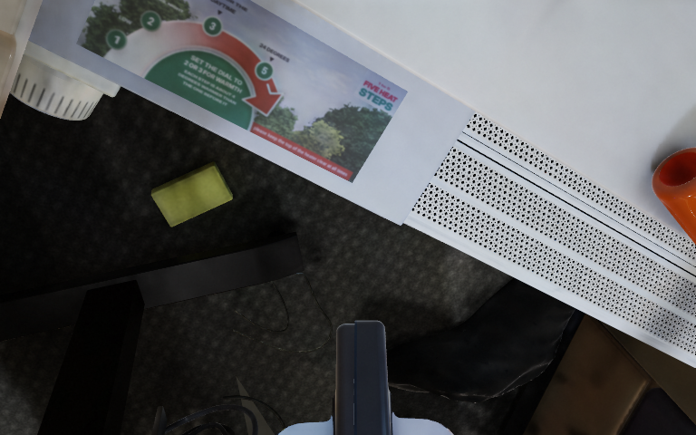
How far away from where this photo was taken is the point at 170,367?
124.6 cm

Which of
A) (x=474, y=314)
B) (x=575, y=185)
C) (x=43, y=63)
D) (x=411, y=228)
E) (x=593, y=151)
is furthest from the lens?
(x=474, y=314)

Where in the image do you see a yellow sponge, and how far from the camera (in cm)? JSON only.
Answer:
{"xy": [176, 202], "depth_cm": 108.8}

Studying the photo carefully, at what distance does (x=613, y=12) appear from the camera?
0.928 ft

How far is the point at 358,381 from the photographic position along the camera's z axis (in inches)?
5.27

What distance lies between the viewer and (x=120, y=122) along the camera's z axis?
1040 millimetres

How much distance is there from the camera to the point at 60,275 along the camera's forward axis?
1.13 metres

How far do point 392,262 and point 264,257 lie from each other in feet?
0.86

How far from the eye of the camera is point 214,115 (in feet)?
1.45

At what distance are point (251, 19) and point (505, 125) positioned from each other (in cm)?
20.0

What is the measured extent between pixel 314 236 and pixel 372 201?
701mm

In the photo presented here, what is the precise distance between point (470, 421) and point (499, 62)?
1.28 metres

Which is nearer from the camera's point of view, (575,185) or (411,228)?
(575,185)

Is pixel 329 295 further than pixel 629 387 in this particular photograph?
Yes

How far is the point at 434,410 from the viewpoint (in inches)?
55.36

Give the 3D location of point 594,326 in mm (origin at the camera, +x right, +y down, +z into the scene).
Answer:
(442, 196, 1189)

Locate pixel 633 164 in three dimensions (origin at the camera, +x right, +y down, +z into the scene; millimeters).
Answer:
(137, -25, 317)

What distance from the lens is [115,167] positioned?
1.07m
